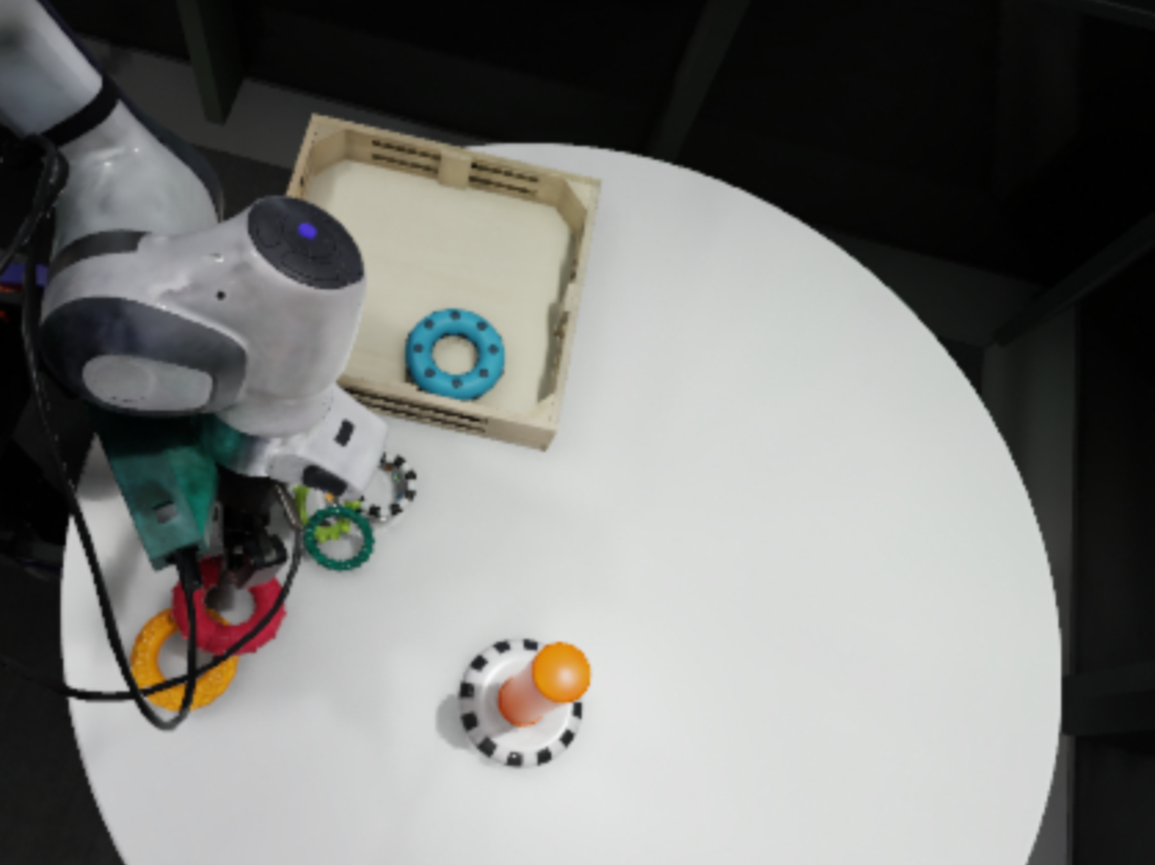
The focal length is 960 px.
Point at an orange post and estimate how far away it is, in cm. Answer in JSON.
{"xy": [530, 679], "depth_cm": 65.2}
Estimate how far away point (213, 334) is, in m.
0.53
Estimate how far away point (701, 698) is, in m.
0.84
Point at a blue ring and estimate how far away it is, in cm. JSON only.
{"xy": [428, 378], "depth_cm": 89.5}
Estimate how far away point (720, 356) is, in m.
0.97
